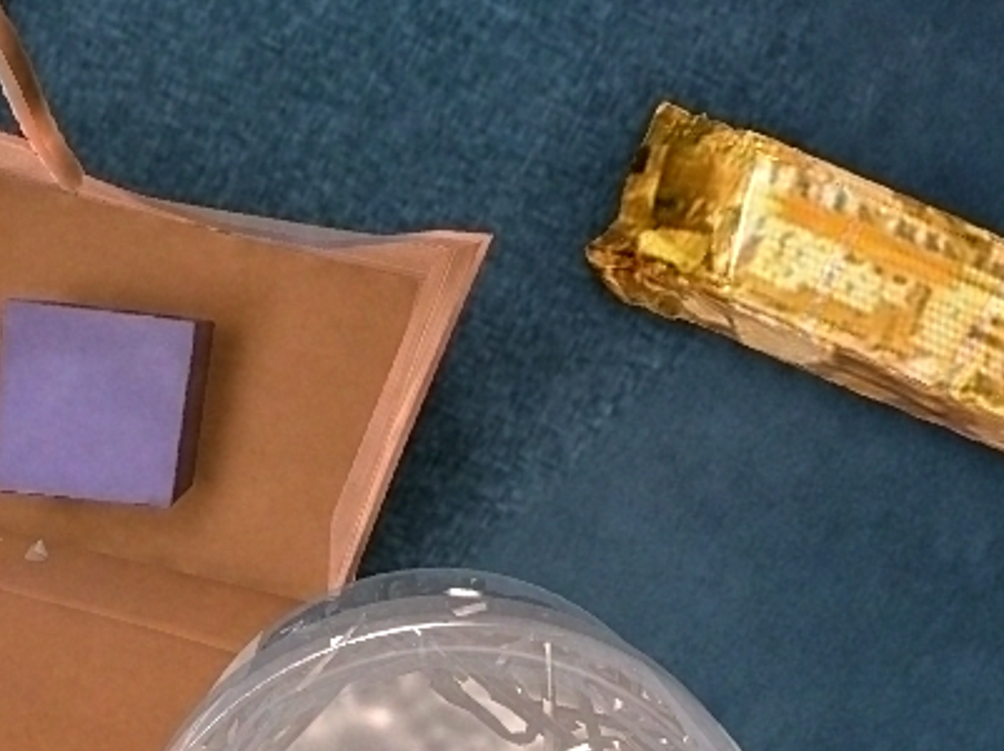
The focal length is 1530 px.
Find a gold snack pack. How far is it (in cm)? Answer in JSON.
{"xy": [817, 266], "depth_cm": 41.8}
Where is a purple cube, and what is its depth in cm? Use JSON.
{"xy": [71, 419], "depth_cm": 40.8}
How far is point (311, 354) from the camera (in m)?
0.462
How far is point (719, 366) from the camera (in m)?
0.464
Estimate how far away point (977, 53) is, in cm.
45.2
